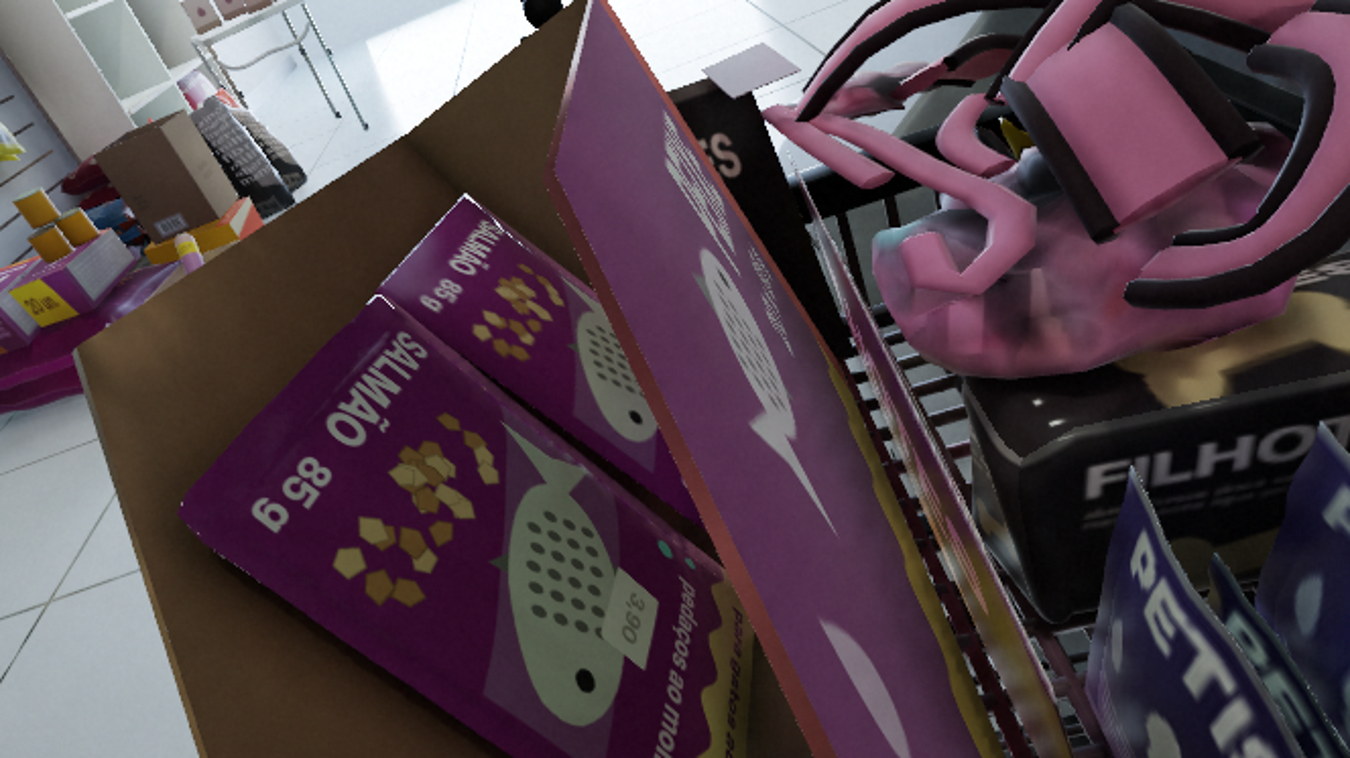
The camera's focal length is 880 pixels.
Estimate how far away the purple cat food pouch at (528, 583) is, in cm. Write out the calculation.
Actual span ≈ 13.7 cm
Edges: (269, 402), (746, 735)
Apparent span = √((746 − 269)² + (735 − 402)²) = 582 px
Depth = focal length × actual span / apparent span = 880 × 13.7 / 582 = 20.7 cm
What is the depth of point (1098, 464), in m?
0.21
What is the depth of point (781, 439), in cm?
15.5
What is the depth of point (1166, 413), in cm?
20.1
